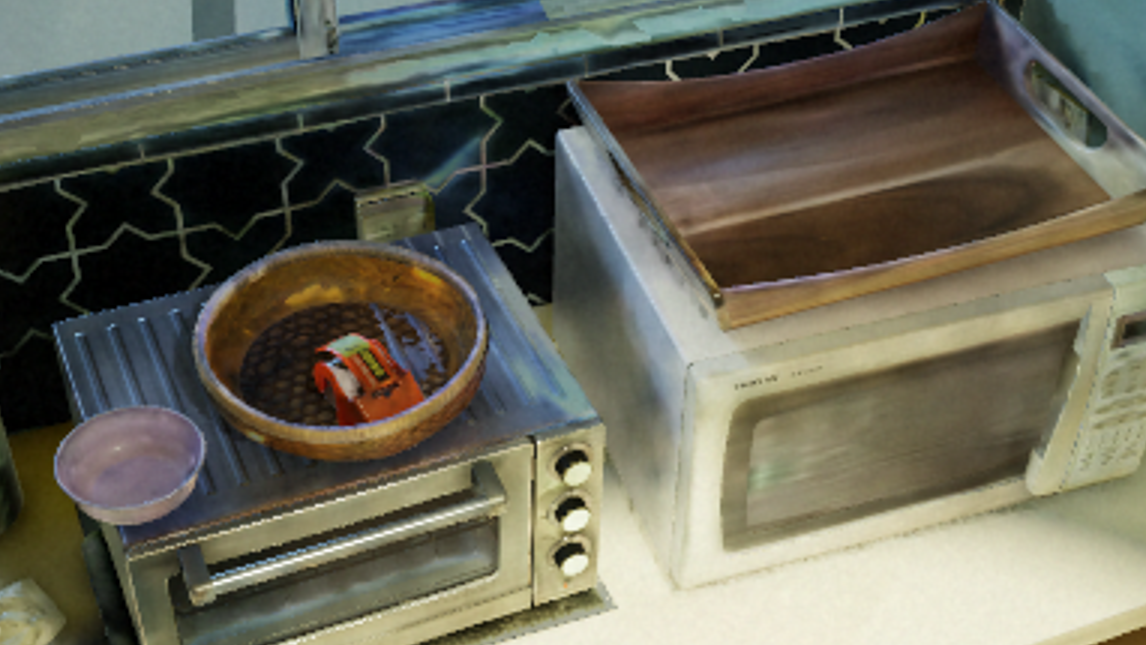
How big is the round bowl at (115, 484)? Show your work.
Actual size ≈ 11.4 cm
Edge pixels: (54, 465), (201, 465)
Apparent size = 201 - 54 = 147 px
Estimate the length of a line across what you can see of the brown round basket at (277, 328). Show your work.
Actual size ≈ 25.6 cm
Edge pixels: (195, 351), (489, 351)
Apparent size = 489 - 195 = 294 px
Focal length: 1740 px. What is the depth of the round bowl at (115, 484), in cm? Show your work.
Depth = focal length × actual size / apparent size = 1740 × 11.4 / 147 = 134.9 cm
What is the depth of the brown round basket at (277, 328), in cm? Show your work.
Depth = focal length × actual size / apparent size = 1740 × 25.6 / 294 = 151.5 cm
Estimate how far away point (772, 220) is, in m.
1.67
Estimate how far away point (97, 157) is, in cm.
166.1
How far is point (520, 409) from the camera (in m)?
1.54
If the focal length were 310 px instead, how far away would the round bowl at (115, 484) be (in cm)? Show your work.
Depth = focal length × actual size / apparent size = 310 × 11.4 / 147 = 24.0 cm
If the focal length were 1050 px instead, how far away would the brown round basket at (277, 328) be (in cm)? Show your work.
Depth = focal length × actual size / apparent size = 1050 × 25.6 / 294 = 91.4 cm
